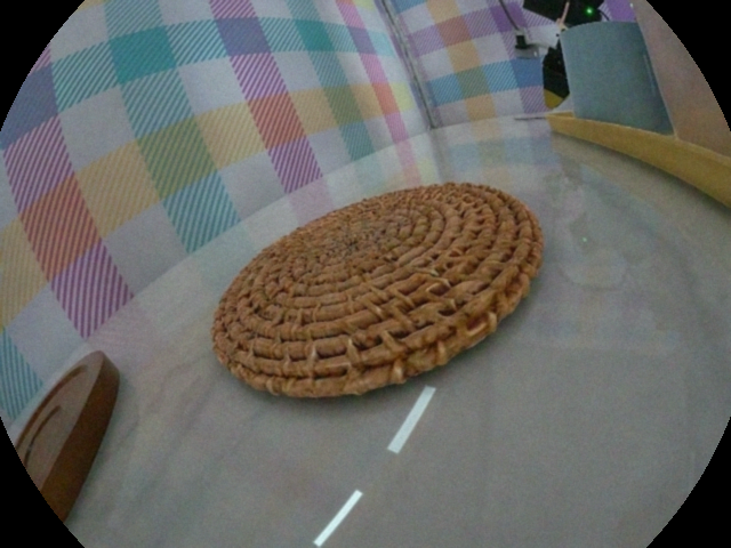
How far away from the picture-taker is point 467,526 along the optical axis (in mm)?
19

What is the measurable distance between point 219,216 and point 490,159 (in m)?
0.319

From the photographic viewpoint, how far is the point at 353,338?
4.5 cm

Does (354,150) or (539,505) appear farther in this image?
(354,150)

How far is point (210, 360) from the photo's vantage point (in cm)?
6.6

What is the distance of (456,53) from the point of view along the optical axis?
57.6cm

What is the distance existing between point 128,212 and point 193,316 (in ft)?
0.819

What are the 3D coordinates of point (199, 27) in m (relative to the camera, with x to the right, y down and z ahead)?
(-0.251, -0.372, 0.229)

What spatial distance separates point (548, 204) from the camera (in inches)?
3.00

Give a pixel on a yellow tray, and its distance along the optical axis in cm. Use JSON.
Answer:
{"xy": [579, 128], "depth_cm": 13.7}

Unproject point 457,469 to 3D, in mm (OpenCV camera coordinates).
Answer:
(12, 25, 26)

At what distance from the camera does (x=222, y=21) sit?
0.826 ft

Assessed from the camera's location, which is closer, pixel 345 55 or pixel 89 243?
pixel 89 243

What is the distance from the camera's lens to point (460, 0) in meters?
0.451

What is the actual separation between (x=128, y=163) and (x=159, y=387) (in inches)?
12.16

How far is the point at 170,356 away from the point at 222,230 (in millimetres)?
286

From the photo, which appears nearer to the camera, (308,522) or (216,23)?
(308,522)

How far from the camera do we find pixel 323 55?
16.54 inches

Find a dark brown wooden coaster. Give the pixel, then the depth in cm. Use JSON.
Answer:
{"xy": [86, 395], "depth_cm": 4.8}

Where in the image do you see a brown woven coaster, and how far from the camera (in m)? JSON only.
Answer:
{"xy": [393, 254], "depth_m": 0.069}
